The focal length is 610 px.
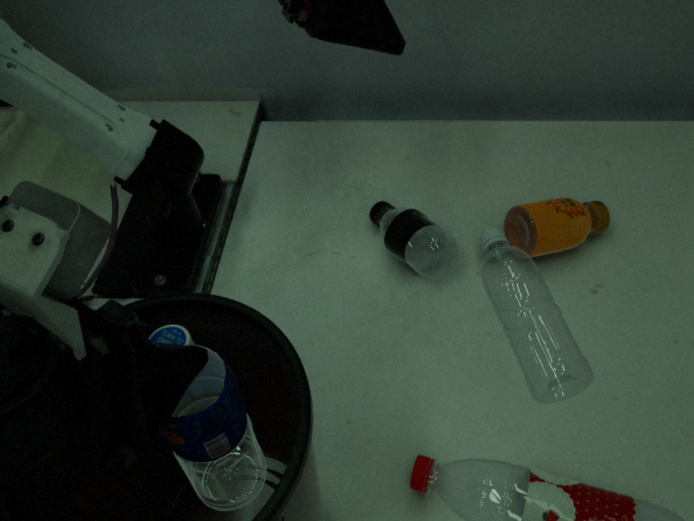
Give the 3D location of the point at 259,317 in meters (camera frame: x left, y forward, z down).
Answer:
(0.060, 0.424, 0.039)

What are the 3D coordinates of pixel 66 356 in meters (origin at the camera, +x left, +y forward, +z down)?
(0.135, 0.295, 0.046)

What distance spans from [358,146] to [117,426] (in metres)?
0.64

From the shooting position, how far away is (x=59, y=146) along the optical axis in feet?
3.12

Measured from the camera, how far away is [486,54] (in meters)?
0.88

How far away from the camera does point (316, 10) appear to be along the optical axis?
48.0 cm

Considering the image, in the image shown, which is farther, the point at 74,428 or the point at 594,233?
the point at 594,233

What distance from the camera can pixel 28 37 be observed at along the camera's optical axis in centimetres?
93.4

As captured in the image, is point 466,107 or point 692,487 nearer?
point 692,487

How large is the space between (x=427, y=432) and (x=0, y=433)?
1.422 feet

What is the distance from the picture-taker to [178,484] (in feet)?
1.99

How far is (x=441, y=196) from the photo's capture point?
2.728ft

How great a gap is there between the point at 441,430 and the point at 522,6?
56.3 centimetres

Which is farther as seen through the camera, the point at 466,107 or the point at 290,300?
the point at 466,107

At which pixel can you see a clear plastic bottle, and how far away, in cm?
(515, 289), 65.2 cm

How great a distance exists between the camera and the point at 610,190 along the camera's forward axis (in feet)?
2.67

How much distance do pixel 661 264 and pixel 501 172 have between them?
23.8 cm

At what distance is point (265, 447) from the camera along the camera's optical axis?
61.8cm
